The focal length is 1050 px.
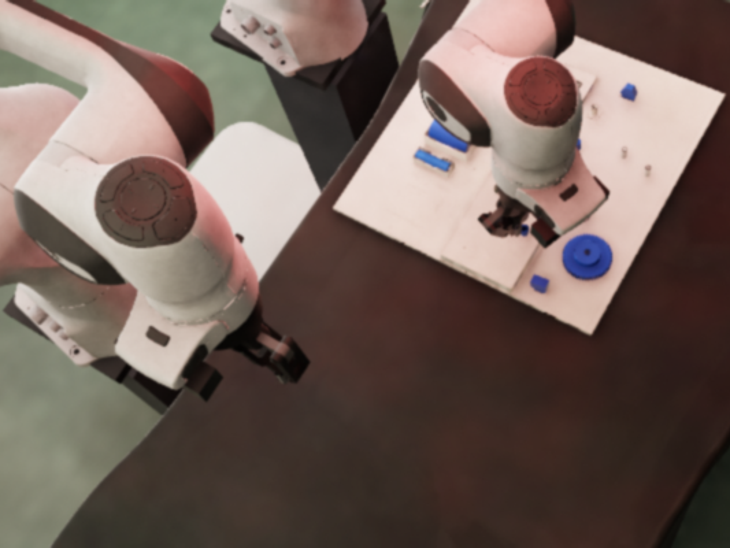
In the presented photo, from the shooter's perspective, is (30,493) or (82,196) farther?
(30,493)

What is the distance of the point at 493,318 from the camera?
1.319 meters

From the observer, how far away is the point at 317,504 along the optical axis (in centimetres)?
126.1

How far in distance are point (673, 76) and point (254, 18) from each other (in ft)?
1.924

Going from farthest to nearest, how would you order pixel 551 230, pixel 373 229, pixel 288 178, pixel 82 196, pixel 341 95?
pixel 288 178
pixel 341 95
pixel 373 229
pixel 551 230
pixel 82 196

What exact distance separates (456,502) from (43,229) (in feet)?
2.121

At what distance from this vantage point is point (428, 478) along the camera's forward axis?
1.252m

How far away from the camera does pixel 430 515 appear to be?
1.234 metres

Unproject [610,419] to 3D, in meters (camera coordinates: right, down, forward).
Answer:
(0.292, 0.174, 1.243)

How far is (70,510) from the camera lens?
209.4 cm

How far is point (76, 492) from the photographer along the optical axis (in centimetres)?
210.7

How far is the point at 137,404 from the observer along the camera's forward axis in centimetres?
216.1

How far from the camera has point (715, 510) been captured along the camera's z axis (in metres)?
1.891

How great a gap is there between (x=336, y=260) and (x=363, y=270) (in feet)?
0.136

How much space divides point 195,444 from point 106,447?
2.900 feet

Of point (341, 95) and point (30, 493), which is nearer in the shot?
point (341, 95)

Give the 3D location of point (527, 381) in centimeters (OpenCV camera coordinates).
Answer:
(20.0, 13.2, 127.9)
